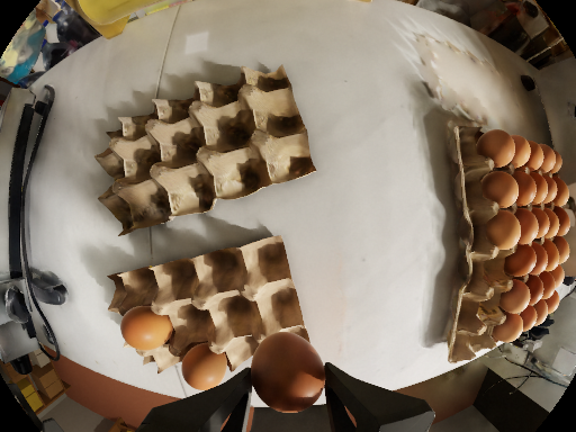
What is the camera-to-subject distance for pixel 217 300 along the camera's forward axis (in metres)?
0.194

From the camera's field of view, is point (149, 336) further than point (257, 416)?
No

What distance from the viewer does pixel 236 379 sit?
0.086m

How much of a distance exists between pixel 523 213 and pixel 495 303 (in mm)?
120

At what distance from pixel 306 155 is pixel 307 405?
0.197 metres

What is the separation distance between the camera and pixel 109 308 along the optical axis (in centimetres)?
18.3

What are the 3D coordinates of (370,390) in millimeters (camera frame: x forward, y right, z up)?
(62, 30, -64)

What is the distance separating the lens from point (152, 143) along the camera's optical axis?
0.627ft

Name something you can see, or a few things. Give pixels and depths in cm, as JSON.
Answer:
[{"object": "small egg tray", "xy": [132, 150], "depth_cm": 18.5}, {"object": "large paper egg tray", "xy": [473, 307], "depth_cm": 19.0}, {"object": "brown egg", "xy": [281, 362], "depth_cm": 9.8}]

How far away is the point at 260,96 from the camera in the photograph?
178 millimetres

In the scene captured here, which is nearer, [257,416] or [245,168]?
[245,168]

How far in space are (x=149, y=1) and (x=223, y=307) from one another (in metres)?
0.396

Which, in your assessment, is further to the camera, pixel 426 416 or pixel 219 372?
pixel 219 372

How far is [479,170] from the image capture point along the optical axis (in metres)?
0.179

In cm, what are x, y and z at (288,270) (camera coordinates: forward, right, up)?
(19.3, 0.0, -4.8)

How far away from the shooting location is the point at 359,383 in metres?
0.072

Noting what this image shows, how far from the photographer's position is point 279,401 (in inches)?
3.34
